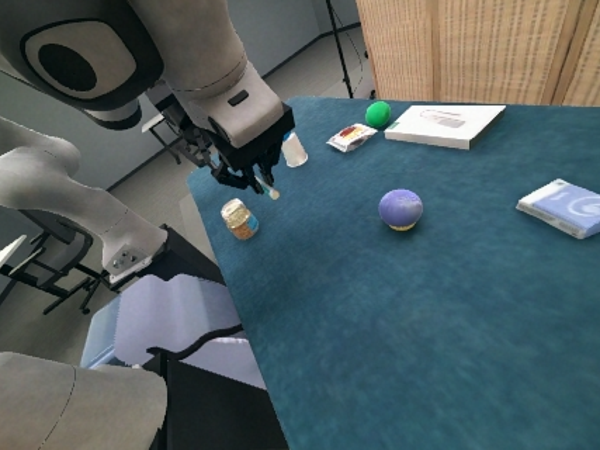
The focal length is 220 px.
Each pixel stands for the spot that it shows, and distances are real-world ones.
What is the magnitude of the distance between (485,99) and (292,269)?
1.200m

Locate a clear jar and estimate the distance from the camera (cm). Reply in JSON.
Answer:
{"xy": [249, 227], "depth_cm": 52.9}

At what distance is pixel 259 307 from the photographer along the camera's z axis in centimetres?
41.1

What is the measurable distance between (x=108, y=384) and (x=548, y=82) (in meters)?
1.429

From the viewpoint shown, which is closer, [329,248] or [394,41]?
[329,248]

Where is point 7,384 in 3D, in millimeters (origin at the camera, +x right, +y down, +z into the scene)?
(-312, 170, 209)

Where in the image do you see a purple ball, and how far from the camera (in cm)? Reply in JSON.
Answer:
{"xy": [395, 213], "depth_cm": 36.2}

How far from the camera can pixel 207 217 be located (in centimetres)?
70.6

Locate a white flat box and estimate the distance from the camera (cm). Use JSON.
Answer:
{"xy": [475, 118], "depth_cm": 48.2}

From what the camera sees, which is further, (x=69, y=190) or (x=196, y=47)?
(x=69, y=190)

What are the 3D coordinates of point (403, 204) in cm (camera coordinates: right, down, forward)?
(15.4, -3.1, 35.6)

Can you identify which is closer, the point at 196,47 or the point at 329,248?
the point at 196,47

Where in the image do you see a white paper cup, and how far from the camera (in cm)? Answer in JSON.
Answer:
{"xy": [294, 149], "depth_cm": 65.1}

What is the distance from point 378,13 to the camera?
1244mm

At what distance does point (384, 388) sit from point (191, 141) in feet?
1.684

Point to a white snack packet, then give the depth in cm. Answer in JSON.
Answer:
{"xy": [356, 138], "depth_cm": 60.3}

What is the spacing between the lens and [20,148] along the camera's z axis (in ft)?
1.456

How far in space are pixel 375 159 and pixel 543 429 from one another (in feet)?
1.577

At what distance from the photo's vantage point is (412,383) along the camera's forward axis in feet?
0.886

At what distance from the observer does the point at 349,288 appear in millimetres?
371

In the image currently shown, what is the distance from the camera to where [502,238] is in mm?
338

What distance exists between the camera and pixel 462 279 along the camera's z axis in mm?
322
